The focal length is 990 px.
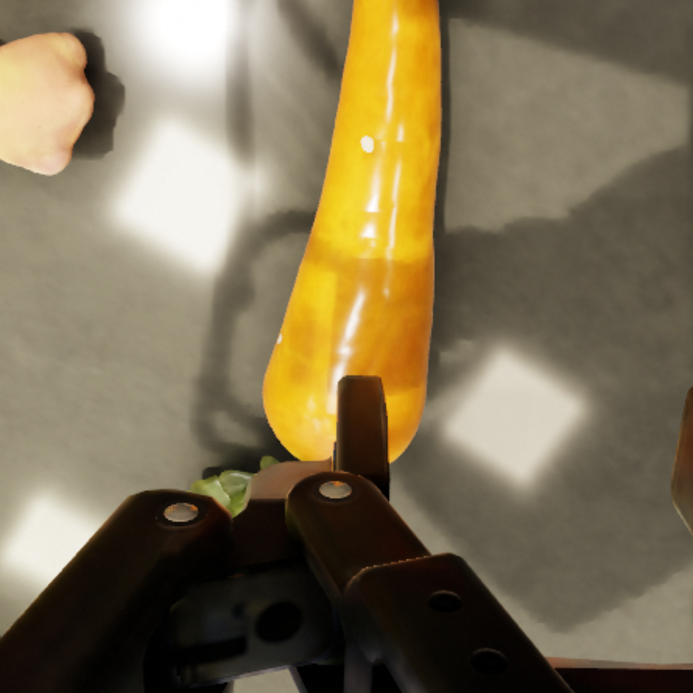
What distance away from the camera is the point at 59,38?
230 millimetres

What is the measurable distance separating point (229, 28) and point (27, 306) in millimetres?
92

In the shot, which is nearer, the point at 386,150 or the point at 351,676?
the point at 351,676

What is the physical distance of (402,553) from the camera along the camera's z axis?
0.11 meters

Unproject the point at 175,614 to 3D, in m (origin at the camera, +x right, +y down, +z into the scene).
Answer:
(-0.019, 0.030, 0.111)

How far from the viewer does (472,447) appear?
0.917ft

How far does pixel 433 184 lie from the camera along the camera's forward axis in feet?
0.77

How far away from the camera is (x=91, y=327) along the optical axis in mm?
269

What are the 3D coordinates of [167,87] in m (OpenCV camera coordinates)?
(-0.045, -0.064, 0.248)

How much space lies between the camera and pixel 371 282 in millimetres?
228

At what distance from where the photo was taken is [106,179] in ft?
0.84

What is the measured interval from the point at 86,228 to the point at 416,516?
12.3 centimetres

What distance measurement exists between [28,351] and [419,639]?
20.9 centimetres

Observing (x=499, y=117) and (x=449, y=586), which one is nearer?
(x=449, y=586)

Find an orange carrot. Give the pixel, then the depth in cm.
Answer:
(343, 323), 23.0 cm

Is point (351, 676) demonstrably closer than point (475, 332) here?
Yes

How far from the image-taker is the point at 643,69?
24.5 centimetres

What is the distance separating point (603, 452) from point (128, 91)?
0.16 m
